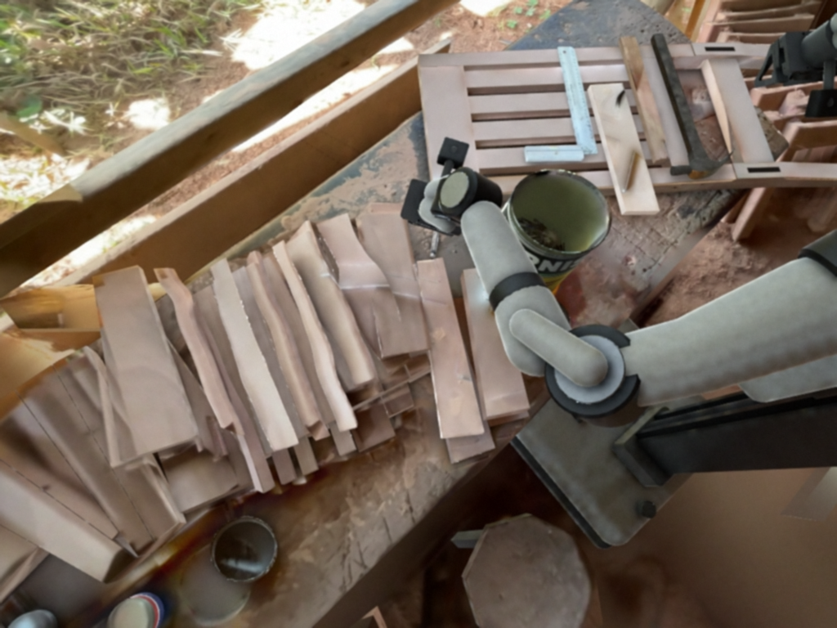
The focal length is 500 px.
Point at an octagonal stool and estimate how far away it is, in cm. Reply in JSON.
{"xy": [527, 592], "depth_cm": 91.3}
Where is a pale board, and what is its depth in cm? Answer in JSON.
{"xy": [626, 140], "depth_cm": 100.0}
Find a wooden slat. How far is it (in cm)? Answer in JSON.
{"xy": [338, 237], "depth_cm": 89.3}
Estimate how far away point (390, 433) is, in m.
0.822
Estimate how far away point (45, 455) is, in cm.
75.3
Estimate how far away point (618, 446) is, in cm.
126.2
